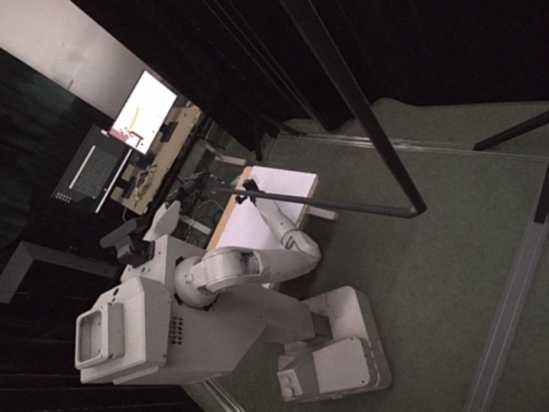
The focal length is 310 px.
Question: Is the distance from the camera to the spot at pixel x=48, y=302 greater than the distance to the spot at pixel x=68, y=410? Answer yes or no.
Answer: Yes

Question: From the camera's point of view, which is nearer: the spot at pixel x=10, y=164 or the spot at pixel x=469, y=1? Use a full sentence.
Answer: For the spot at pixel x=10, y=164 versus the spot at pixel x=469, y=1, closer to the camera is the spot at pixel x=469, y=1.

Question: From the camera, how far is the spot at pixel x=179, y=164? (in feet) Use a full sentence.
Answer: From the look of it, the spot at pixel x=179, y=164 is 7.7 ft from the camera.

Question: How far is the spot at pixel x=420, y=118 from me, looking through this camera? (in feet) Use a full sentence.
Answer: The distance between the lens and the spot at pixel x=420, y=118 is 7.2 ft.

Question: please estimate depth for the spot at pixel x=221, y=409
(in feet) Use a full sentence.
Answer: The range from the camera to the spot at pixel x=221, y=409 is 7.1 ft.

